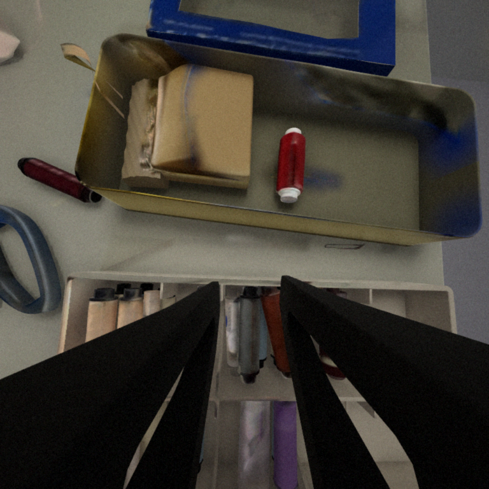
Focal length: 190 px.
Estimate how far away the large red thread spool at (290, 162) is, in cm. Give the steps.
Actual span ≈ 6.0 cm
Edge pixels: (288, 203), (293, 128)
Apparent span = √((293 − 288)² + (203 − 128)²) = 75 px
Depth = focal length × actual span ÷ apparent span = 190 × 6.0 ÷ 75 = 15.2 cm
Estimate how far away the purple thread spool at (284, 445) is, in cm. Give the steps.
Actual span ≈ 1.4 cm
Edge pixels: (273, 445), (296, 445)
Apparent span = 296 − 273 = 23 px
Depth = focal length × actual span ÷ apparent span = 190 × 1.4 ÷ 23 = 11.6 cm
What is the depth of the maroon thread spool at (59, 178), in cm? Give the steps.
Actual span ≈ 1.5 cm
Edge pixels: (55, 189), (64, 170)
Apparent span = √((64 − 55)² + (189 − 170)²) = 21 px
Depth = focal length × actual span ÷ apparent span = 190 × 1.5 ÷ 21 = 13.6 cm
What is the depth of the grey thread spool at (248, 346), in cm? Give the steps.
Actual span ≈ 6.1 cm
Edge pixels: (248, 383), (249, 286)
Apparent span = √((249 − 248)² + (383 − 286)²) = 97 px
Depth = focal length × actual span ÷ apparent span = 190 × 6.1 ÷ 97 = 11.9 cm
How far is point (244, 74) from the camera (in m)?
0.143
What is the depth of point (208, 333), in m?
0.066
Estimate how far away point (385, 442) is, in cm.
14.6
